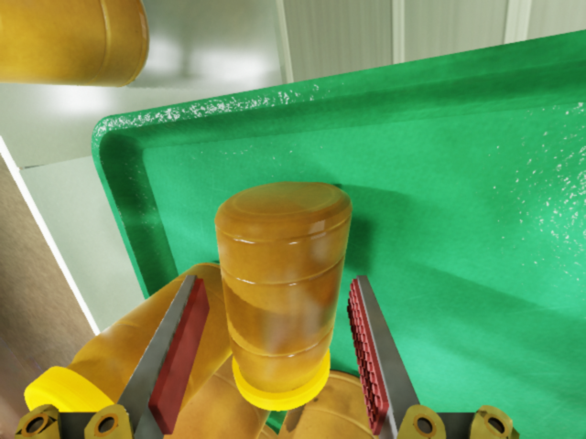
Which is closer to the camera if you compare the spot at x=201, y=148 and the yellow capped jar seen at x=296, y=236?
the yellow capped jar seen at x=296, y=236
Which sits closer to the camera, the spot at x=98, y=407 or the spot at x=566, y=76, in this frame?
the spot at x=566, y=76
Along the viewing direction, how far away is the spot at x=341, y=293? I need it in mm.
roughly 181 millimeters
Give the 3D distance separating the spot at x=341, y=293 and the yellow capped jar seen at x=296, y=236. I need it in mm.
roughly 83 millimeters
